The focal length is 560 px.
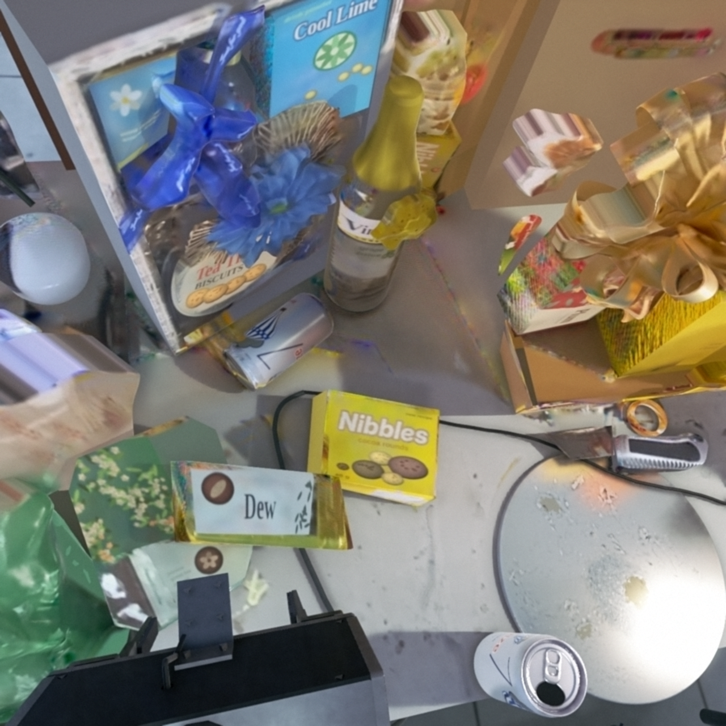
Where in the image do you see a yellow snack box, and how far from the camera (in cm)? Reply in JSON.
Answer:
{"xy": [380, 431], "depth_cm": 55.8}

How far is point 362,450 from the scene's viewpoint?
547 millimetres

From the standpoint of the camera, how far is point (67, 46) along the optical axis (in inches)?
12.05

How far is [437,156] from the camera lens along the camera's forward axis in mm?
603

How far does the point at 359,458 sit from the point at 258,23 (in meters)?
0.365

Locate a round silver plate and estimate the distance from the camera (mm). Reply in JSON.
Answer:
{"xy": [631, 585], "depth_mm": 587}

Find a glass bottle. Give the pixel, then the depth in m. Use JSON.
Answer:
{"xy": [392, 172], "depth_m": 0.485}

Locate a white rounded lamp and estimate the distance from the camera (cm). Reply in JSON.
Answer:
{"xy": [38, 240], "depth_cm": 58.9}

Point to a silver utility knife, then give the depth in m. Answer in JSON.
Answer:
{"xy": [637, 459], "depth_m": 0.626}

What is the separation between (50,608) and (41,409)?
0.567ft

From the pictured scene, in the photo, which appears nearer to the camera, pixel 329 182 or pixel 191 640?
pixel 191 640

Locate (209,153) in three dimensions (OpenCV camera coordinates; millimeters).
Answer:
(-110, -150, 405)

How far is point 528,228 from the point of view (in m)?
0.497

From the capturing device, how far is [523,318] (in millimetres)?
542

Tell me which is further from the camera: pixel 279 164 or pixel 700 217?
pixel 279 164

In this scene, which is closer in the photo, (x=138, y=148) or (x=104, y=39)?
(x=104, y=39)

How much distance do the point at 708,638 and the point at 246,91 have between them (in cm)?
66.8

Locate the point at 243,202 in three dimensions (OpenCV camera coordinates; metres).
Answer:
(-0.101, -0.135, 0.473)

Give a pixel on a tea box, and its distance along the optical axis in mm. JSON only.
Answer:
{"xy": [278, 508], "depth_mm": 480}

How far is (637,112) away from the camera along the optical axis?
364mm

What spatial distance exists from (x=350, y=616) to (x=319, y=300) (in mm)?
369

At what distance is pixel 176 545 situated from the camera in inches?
19.02

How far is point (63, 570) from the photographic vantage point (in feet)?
1.598
